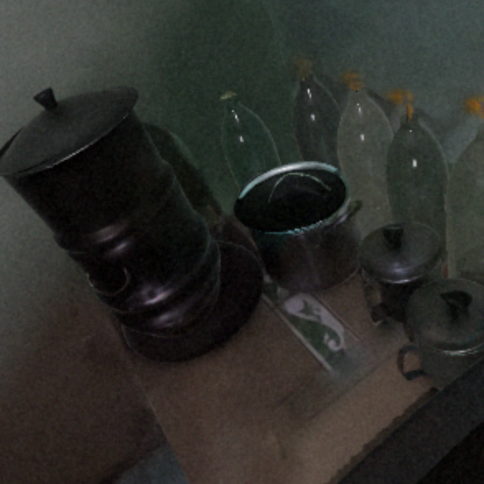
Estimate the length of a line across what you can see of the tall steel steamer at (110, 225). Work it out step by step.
True span ≈ 19.6 cm
Endpoints: (72, 259), (174, 171)
Span in the image = sqrt((174 - 72)^2 + (259 - 171)^2) = 135 px
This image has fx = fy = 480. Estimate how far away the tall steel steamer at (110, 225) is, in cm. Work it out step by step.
Depth = focal length * true span / span in the image = 480 * 19.6 / 135 = 69.7 cm
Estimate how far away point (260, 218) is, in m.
0.762
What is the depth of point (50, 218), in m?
0.641
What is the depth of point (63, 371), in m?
1.030
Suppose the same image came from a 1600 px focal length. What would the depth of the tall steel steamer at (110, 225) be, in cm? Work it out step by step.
Depth = focal length * true span / span in the image = 1600 * 19.6 / 135 = 232.3 cm
